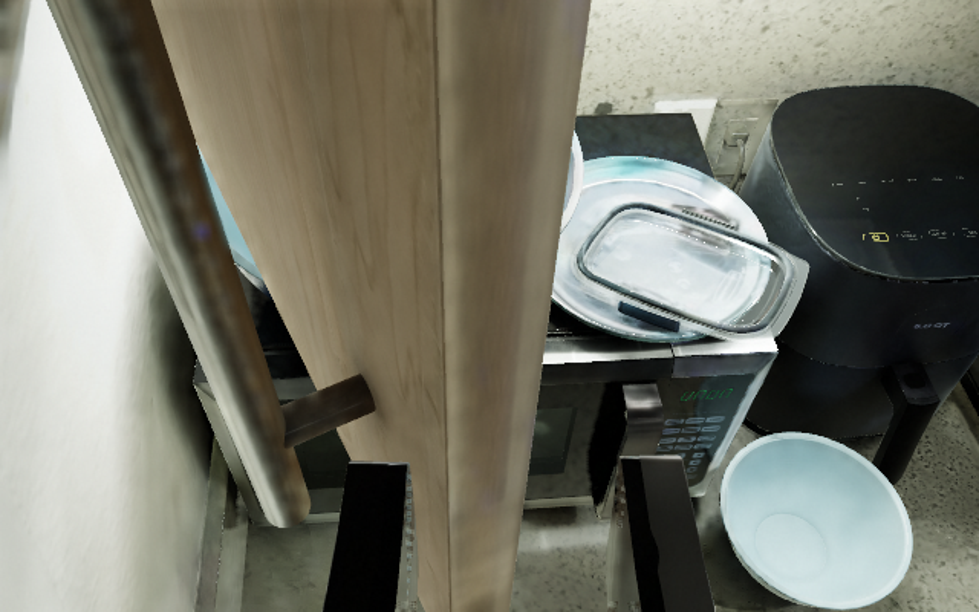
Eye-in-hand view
- What's the camera's distance to the clear lid near x=650, y=274?
[A] 74.0 cm [B] 105.1 cm
- A
- From where this photo was taken, how far away is the small light blue bowl near x=787, y=513?
[A] 184.3 cm [B] 371.7 cm [C] 749.6 cm [D] 91.4 cm
- D
- The clear lid near x=650, y=274: how long?
[A] 33.5 cm [B] 108.6 cm [C] 60.4 cm [D] 18.6 cm
- D
- Distance of the small light blue bowl near x=787, y=513 relative to the clear lid near x=650, y=274?
[A] 19.1 cm [B] 65.5 cm [C] 35.4 cm
- C
